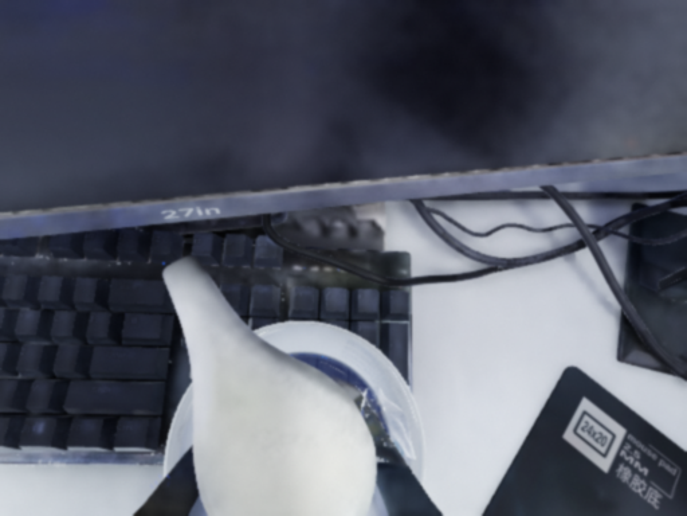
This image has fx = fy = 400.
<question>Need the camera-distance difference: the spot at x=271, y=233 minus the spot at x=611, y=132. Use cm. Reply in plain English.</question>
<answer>The spot at x=271, y=233 is farther from the camera than the spot at x=611, y=132 by 7.9 centimetres.</answer>
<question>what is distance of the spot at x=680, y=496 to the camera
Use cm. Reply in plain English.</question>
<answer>The photo places the spot at x=680, y=496 at a depth of 26.9 centimetres.</answer>
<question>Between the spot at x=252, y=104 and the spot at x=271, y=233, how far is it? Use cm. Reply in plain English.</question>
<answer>Straight-line distance, the spot at x=271, y=233 to the spot at x=252, y=104: 13.0 centimetres.</answer>
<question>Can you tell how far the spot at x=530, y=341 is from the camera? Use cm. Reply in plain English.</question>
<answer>From the lens, the spot at x=530, y=341 is about 30.3 centimetres away.</answer>
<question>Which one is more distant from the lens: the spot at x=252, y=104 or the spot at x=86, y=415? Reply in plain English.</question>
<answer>Comparing how far the spot at x=252, y=104 and the spot at x=86, y=415 are from the camera, the farther is the spot at x=86, y=415.</answer>
